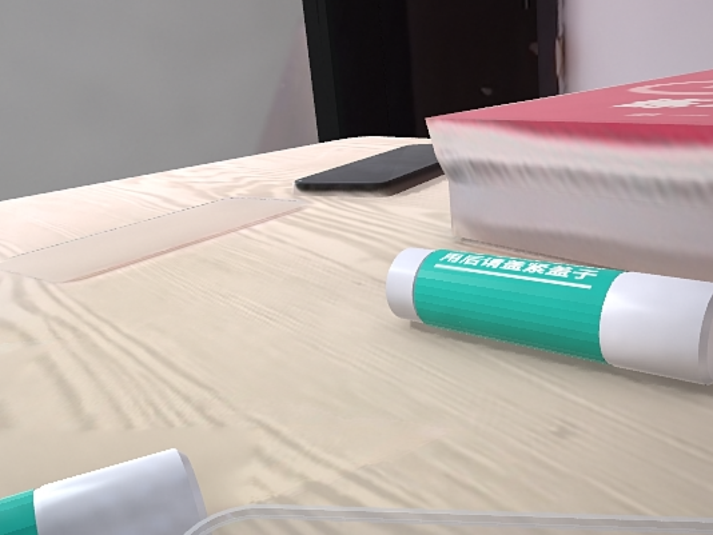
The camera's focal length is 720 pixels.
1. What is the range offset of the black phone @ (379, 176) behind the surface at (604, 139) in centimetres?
23.2cm
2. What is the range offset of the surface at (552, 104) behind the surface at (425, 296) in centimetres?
10.1cm
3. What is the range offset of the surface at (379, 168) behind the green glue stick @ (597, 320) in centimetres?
32.8cm
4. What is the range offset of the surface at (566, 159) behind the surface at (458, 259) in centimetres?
4.5cm
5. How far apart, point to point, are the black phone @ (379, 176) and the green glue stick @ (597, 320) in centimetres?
30.7cm
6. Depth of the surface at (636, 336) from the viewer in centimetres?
17.7cm
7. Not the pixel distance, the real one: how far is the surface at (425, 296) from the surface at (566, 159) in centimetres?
8.5cm
